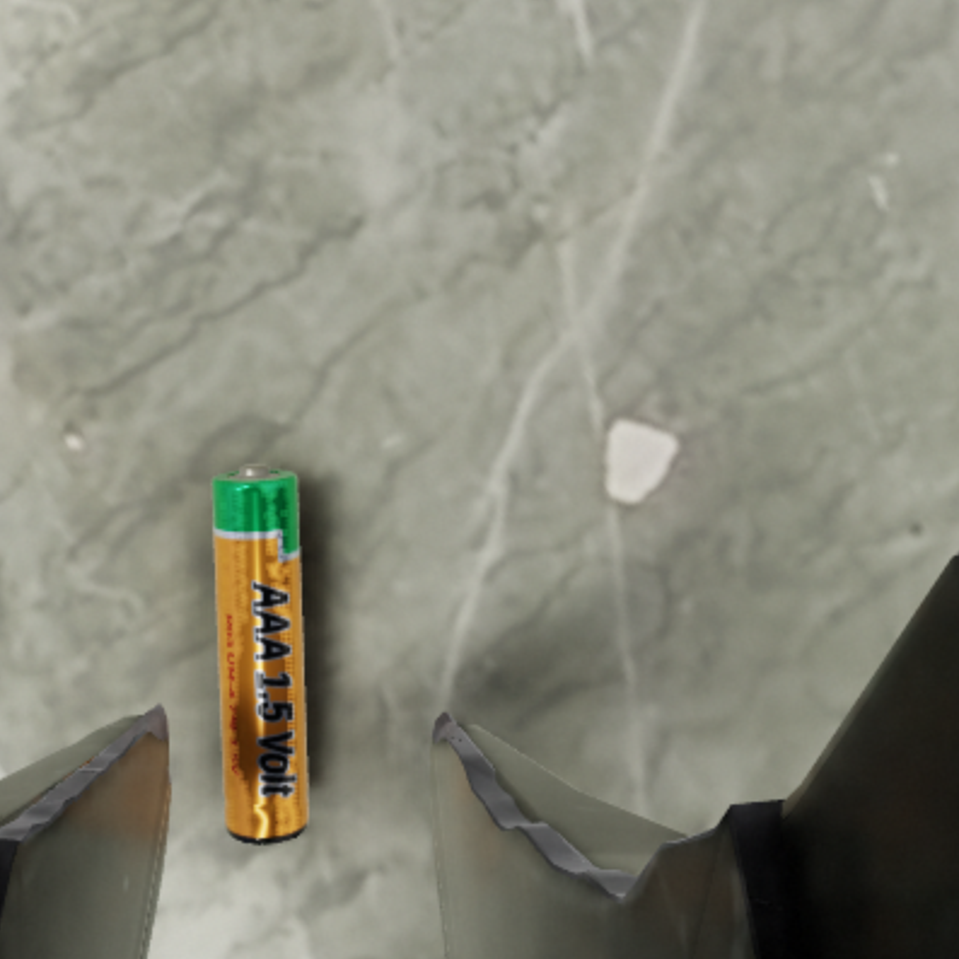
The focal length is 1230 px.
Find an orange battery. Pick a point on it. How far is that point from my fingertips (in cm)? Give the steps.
Where the fingertips would meet: at (294, 699), depth ~ 13.5 cm
Orange battery: at (250, 593), depth ~ 14.2 cm
Forward = object depth - fingertip depth = 14.2 - 13.5 = 0.7 cm
Right of the fingertips ~ -0.5 cm
Down from the fingertips ~ -1.0 cm
Distance = sqrt(forward**2 + right**2 + down**2) = sqrt(0.7**2 + (-0.5)**2 + (-1.0)**2) = 1.3 cm
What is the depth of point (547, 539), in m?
0.153
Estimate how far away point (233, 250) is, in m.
0.150
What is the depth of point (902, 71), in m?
0.150
